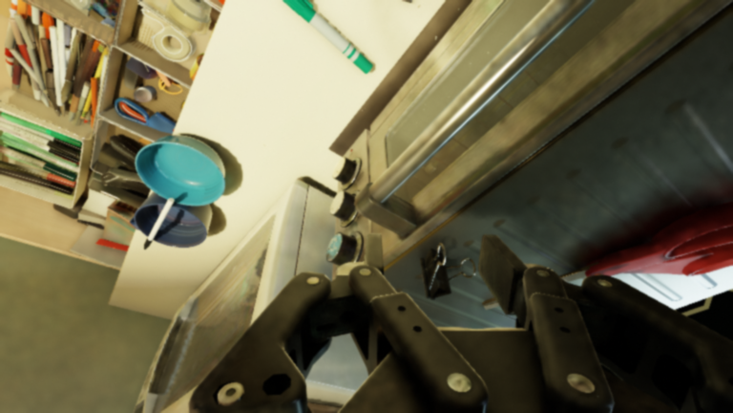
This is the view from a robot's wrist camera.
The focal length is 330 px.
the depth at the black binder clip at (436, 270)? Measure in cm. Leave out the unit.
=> 23.9
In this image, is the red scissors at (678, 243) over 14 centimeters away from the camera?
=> Yes
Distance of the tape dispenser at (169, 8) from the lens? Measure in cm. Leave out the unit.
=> 48.2
